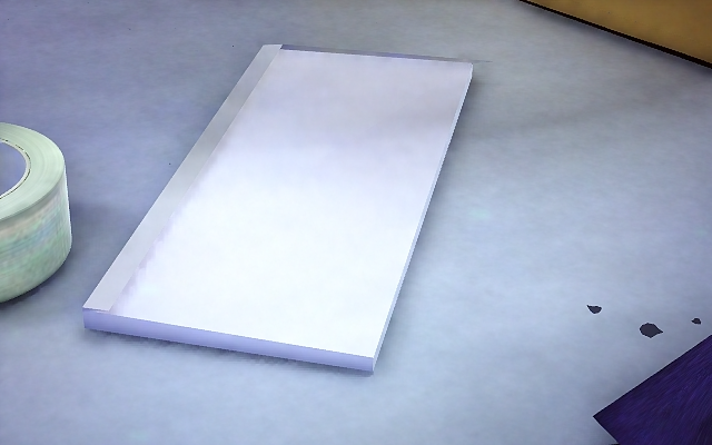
* **true distance the surface at <32, 25> to the flat white rectangle at <304, 198>:** 12.1 cm
* **the flat white rectangle at <304, 198> camera distance:** 28.7 cm
* **3D dist the surface at <610, 71> to the surface at <431, 162>:** 7.5 cm
